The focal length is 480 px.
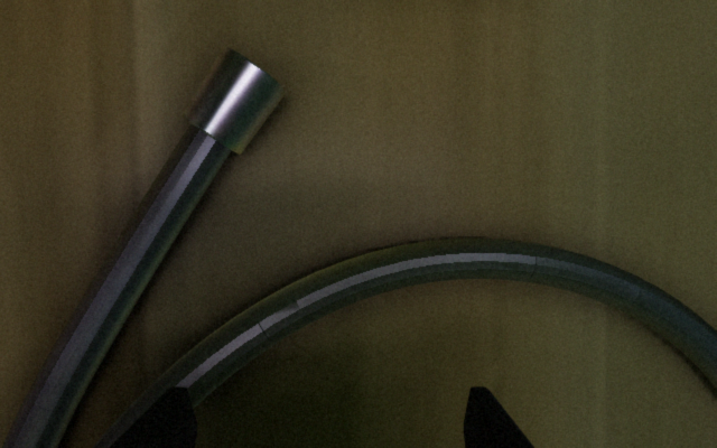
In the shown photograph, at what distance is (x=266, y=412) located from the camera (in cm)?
17.2

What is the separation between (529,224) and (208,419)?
0.452 feet

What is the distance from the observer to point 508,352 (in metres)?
0.187

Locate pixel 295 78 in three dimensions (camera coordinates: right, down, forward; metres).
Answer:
(-0.022, -0.051, 0.168)

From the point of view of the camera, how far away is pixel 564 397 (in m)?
0.193

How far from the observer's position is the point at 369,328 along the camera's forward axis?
0.581 ft

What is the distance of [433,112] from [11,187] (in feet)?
0.470

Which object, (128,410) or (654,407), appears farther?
(654,407)

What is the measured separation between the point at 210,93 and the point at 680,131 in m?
0.183

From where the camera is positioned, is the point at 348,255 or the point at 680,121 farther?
the point at 680,121

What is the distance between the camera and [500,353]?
187 millimetres

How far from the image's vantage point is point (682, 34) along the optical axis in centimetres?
19.5

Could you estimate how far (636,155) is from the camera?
0.193 metres

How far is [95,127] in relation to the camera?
0.516 feet

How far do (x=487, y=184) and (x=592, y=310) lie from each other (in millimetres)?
68

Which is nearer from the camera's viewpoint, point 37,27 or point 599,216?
point 37,27

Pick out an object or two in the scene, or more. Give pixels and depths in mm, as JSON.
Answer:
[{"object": "metal coupling nut", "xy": [245, 109], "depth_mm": 144}, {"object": "silver metal shower hose", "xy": [354, 283], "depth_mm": 159}]

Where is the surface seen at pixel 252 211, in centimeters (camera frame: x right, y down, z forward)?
(-3.7, -0.4, 16.8)
